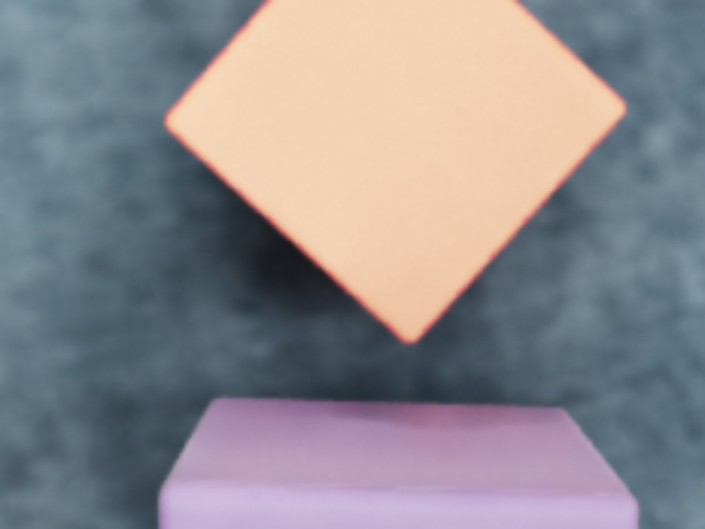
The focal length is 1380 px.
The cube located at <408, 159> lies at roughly 6.1 inches from the camera.
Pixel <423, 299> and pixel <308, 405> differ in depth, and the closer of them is pixel <423, 299>.
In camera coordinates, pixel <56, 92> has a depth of 7.4 inches.
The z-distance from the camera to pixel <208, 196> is 7.5 inches.
